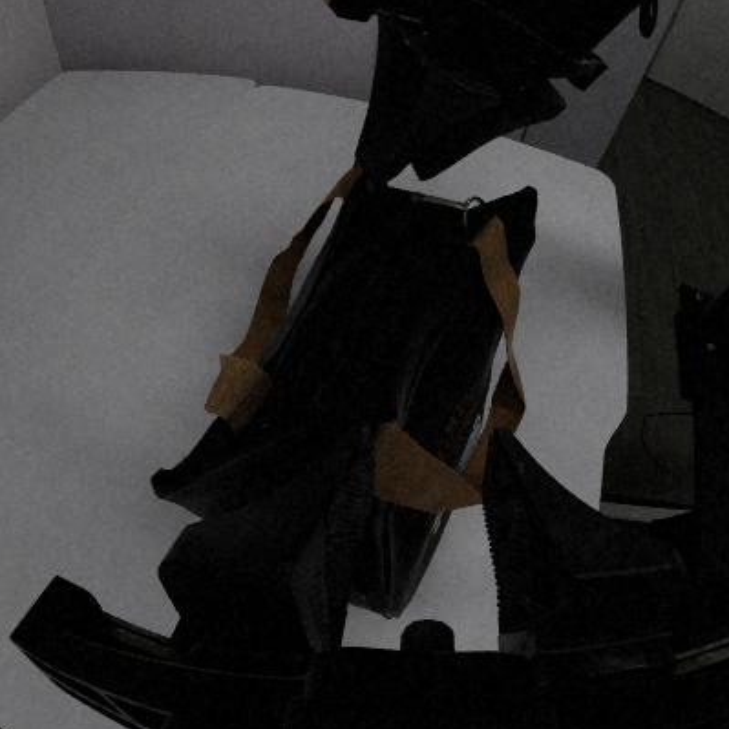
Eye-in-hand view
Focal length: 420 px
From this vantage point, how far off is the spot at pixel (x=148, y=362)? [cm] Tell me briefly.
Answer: The spot at pixel (x=148, y=362) sits about 36.7 cm away.
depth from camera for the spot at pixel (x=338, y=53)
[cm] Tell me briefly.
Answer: 53.3 cm from the camera.
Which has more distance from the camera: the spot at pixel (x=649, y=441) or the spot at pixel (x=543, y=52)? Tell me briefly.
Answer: That's the spot at pixel (x=649, y=441).
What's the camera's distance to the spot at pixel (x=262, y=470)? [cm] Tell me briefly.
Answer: Roughly 19.2 cm from the viewpoint.
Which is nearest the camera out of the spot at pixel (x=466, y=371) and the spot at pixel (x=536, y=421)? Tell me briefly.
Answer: The nearer one is the spot at pixel (x=466, y=371).
